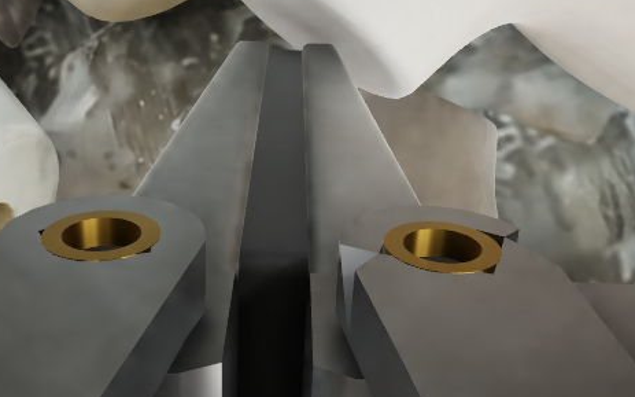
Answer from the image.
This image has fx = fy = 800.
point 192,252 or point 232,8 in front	Point 192,252
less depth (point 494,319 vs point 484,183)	Point 494,319
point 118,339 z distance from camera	0.03m
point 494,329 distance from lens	0.03m
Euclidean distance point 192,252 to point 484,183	0.12m
